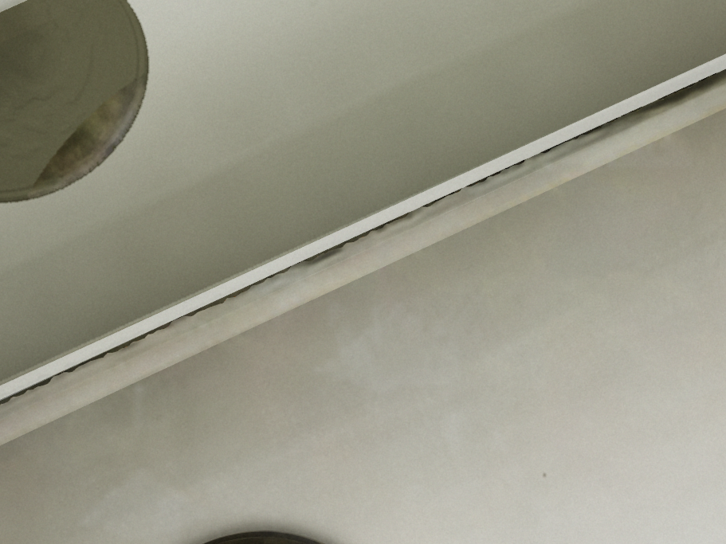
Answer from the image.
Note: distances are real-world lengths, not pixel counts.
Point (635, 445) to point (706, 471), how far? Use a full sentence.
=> Point (635, 445) and point (706, 471) sit about 2.3 cm from each other.
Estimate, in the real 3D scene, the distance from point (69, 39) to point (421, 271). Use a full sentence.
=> The 3D distance between point (69, 39) and point (421, 271) comes to 19.2 cm.
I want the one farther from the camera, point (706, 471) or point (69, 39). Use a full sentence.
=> Checking point (706, 471) against point (69, 39), the farther from the camera turns out to be point (706, 471).
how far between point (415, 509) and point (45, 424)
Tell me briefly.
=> Straight-line distance, point (415, 509) to point (45, 424): 12.5 cm.
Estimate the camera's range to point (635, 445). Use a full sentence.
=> The distance from the camera to point (635, 445) is 37.5 cm.
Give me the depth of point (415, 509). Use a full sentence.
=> From where the picture was taken, point (415, 509) is about 37.8 cm away.
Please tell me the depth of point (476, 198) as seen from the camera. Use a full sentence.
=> Along the camera's viewing axis, point (476, 198) is 38.9 cm out.
